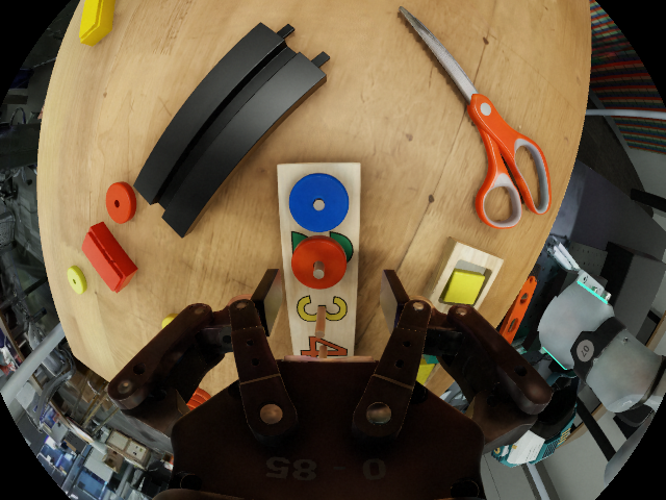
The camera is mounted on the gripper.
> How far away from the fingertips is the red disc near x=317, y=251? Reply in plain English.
The distance from the fingertips to the red disc near x=317, y=251 is 2.1 cm.
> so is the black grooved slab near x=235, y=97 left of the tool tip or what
Yes.
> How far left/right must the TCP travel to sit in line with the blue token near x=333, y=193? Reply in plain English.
The arm's lateral step to align the jaws with the blue token near x=333, y=193 is 0.2 cm right.
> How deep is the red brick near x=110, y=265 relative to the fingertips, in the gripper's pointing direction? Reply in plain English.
Along the gripper's pointing direction, the red brick near x=110, y=265 lies ahead of the fingertips by 1.4 cm.
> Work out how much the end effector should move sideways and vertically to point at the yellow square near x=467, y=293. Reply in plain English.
Getting the TCP in line with the yellow square near x=467, y=293 takes 11.2 cm right and 2.8 cm down.
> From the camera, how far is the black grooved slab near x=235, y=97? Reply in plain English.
Relative to the camera, the black grooved slab near x=235, y=97 sits at a depth of 13.8 cm.
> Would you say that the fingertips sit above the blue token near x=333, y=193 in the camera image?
No.
